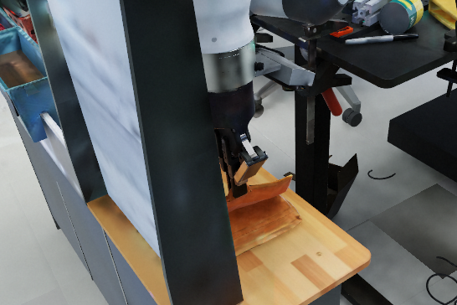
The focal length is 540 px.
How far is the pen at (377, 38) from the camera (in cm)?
97.1
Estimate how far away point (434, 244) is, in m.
1.585
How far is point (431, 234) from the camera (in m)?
1.617
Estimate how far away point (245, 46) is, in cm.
61.9
